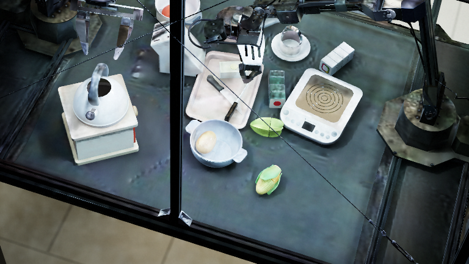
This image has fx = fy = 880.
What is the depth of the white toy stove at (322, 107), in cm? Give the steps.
Physical size: about 15.5 cm
Edges: (291, 92), (349, 121)
Size in the image = sqrt((349 - 291)^2 + (121 - 92)^2) = 65 px
Distance from the camera = focal length * physical size / size in the image = 880 * 15.5 / 65 = 209.8 cm
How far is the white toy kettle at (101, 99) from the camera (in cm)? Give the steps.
Physical size: about 12.1 cm
Edges: (80, 121), (119, 82)
Size in the image = sqrt((119 - 80)^2 + (121 - 82)^2) = 55 px
Distance from the camera = focal length * physical size / size in the image = 880 * 12.1 / 55 = 193.6 cm
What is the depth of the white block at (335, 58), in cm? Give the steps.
Physical size: about 4.8 cm
Edges: (331, 51), (340, 67)
Size in the image = sqrt((340 - 331)^2 + (67 - 51)^2) = 18 px
Distance from the camera = focal length * physical size / size in the image = 880 * 4.8 / 18 = 234.7 cm
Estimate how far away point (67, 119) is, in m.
1.955
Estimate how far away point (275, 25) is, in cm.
230.0
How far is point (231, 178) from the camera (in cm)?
202.1
